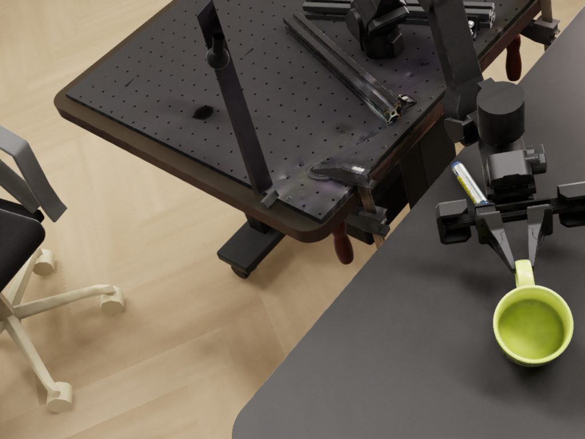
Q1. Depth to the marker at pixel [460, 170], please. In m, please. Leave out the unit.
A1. 1.26

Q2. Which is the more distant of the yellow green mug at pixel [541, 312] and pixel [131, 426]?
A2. pixel [131, 426]

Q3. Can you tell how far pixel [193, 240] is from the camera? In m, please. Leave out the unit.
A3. 2.37

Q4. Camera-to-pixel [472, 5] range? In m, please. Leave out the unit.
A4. 1.41

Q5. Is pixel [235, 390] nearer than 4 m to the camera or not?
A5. Yes.

